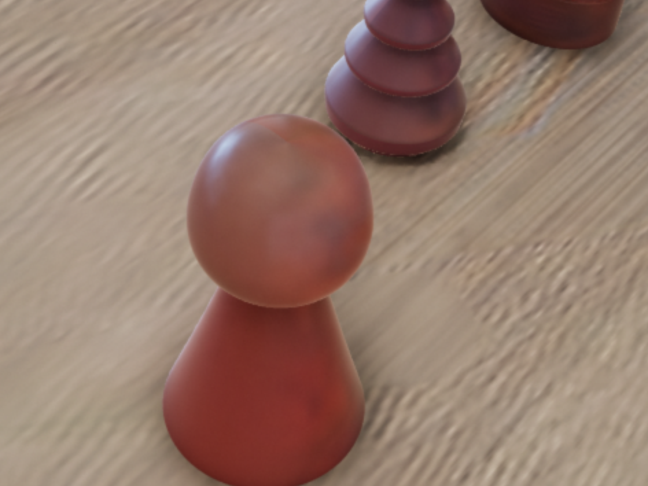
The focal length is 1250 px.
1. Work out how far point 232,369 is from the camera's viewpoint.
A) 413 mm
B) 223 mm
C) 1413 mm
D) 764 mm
B
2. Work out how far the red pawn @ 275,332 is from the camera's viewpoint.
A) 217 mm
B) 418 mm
A
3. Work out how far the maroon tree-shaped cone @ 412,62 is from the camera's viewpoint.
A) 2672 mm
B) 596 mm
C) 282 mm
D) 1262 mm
C
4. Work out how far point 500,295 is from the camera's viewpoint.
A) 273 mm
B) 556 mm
A
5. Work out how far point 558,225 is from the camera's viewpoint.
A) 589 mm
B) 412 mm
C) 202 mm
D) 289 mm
D
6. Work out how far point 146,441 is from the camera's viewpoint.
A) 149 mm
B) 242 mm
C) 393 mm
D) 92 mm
B
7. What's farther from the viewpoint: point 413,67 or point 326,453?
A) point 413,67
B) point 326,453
A
